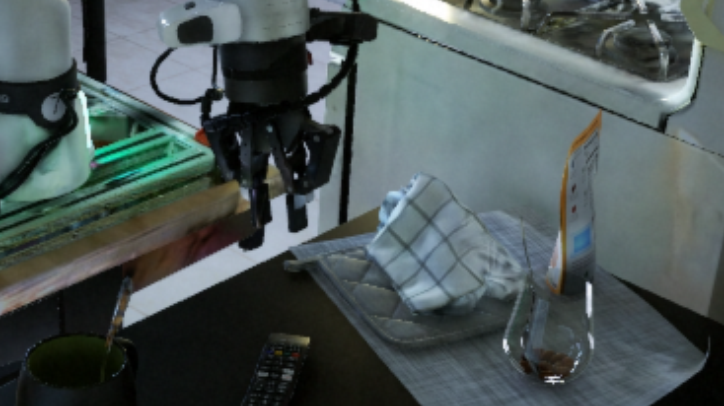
Depth to the surface at (178,375), please.
1.44 metres

What distance is the white checkered cloth at (436,274) from the camera at?
1.55 metres

What's the depth of the surface at (697,401) in this frame?
1.45 metres

Quick one: depth of the grey pot holder at (383,306)?
1.55 metres

Range to the surface at (600,355)?
1.51 metres

Could you estimate how far the surface at (54,156) is from the camera?
1.65 metres

